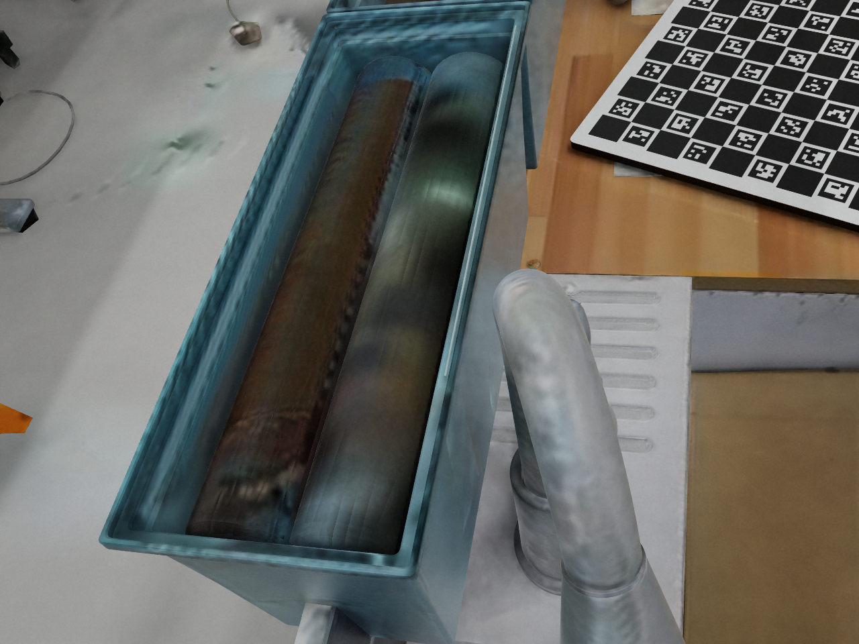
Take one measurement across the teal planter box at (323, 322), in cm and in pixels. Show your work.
Real size ≈ 26.8 cm
Opposite edges: (272, 615), (379, 10)
Size in pixels = √((379 − 272)² + (615 − 10)²) = 614 px
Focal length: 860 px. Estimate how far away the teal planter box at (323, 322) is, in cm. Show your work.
Distance from the camera = focal length × real size / size in pixels = 860 × 26.8 / 614 = 37.5 cm
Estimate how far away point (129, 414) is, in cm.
126.8
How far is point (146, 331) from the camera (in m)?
1.363
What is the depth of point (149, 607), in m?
1.075
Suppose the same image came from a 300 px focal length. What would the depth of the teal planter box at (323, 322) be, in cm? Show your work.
Distance from the camera = focal length × real size / size in pixels = 300 × 26.8 / 614 = 13.1 cm
